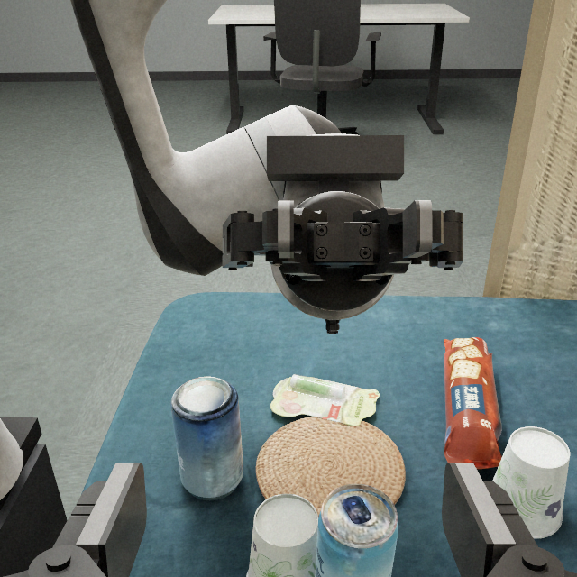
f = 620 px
In three-dimensional space, how far apart are the light blue drink can at <343, 544> and the green lip balm pack at <303, 402>, in cm? Format: JSON
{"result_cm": 32.5}
The red biscuit pack at <471, 416> is how far from the camera, in cm? Format: JSON
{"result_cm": 65.3}
Give the depth of the green lip balm pack at <303, 402> relative to the camera. (in cm) Format: JSON
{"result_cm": 74.2}
For this image, is the light blue drink can at <343, 544> less than 30 centimeters away from the camera? Format: JSON
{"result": false}
